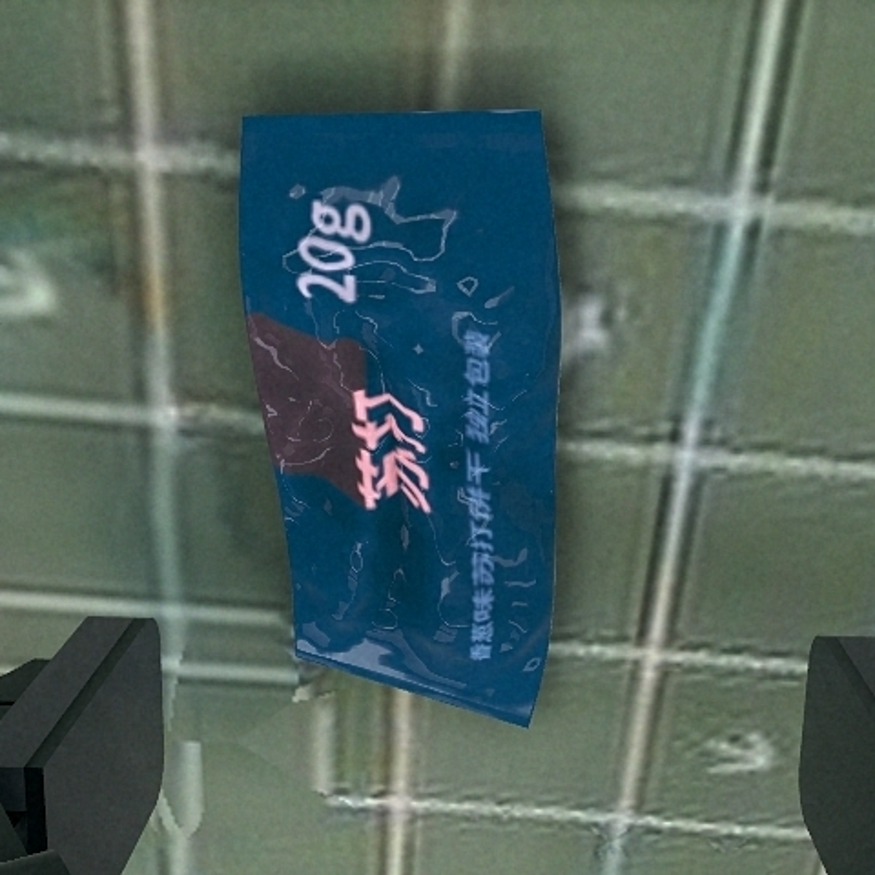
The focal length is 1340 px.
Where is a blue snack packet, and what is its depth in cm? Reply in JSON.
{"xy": [460, 239], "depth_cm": 21.8}
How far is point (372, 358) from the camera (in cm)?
23.1
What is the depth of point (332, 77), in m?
0.217
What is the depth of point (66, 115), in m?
0.221
